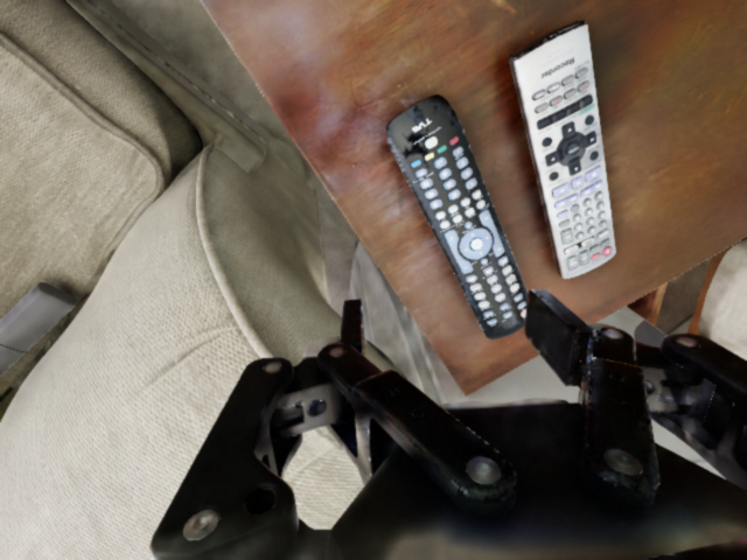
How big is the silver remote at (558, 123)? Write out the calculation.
Real size ≈ 19.1 cm
Edge pixels: (547, 34), (577, 276)
Size in pixels = √((577 − 547)² + (276 − 34)²) = 244 px
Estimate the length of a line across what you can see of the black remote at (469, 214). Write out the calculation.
Real size ≈ 4.8 cm
Edge pixels: (433, 233), (492, 203)
Size in pixels = √((492 − 433)² + (233 − 203)²) = 66 px
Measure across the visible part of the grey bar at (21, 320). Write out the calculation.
Real size ≈ 4.4 cm
Edge pixels: (11, 309), (40, 339)
Size in pixels = √((40 − 11)² + (339 − 309)²) = 42 px
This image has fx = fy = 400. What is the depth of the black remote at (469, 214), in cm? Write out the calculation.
Distance = focal length × real size / size in pixels = 400 × 4.8 / 66 = 29.1 cm
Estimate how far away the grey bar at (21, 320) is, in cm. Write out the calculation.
Distance = focal length × real size / size in pixels = 400 × 4.4 / 42 = 41.9 cm
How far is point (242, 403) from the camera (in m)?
0.10
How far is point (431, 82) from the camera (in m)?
0.27
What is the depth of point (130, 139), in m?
0.39
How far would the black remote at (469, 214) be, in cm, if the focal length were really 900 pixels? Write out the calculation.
Distance = focal length × real size / size in pixels = 900 × 4.8 / 66 = 65.5 cm
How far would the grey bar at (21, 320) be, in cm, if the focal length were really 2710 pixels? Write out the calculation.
Distance = focal length × real size / size in pixels = 2710 × 4.4 / 42 = 283.9 cm
